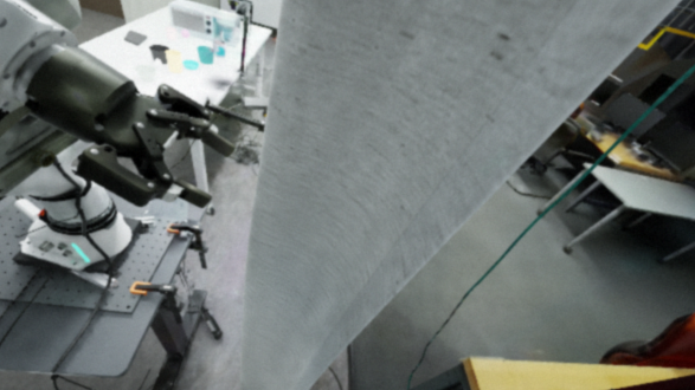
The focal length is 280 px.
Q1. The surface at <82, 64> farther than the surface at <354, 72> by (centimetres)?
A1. 4

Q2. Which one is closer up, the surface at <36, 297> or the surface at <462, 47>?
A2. surface at <462, 47>

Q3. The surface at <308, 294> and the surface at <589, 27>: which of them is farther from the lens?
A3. surface at <308, 294>

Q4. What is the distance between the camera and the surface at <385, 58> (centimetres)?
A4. 18

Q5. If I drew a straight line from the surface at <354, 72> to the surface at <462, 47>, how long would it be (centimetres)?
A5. 7

